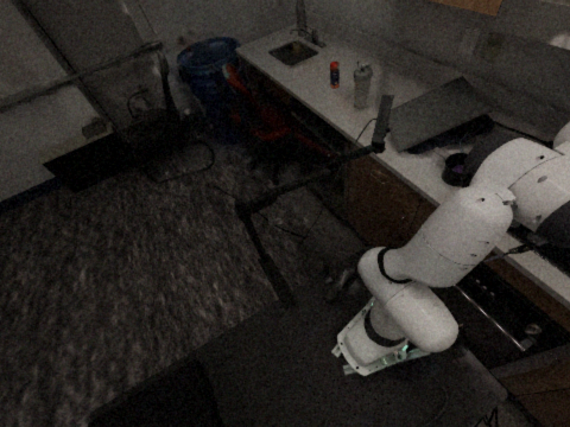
Along the viewing direction, how far away is pixel [320, 88] (millimeters)? Answer in a sentence.
It's about 1680 mm away.

Along the viewing direction, how far away is pixel [569, 95] (millimeters)? Answer in a sentence.
It's about 1083 mm away.

Along the viewing direction, how far away is pixel [469, 56] (millimeters)? Answer in a sentence.
It's about 1321 mm away.

Along the viewing direction, how far away is pixel [473, 246] (millimeters)? Answer in a sentence.
It's about 447 mm away.

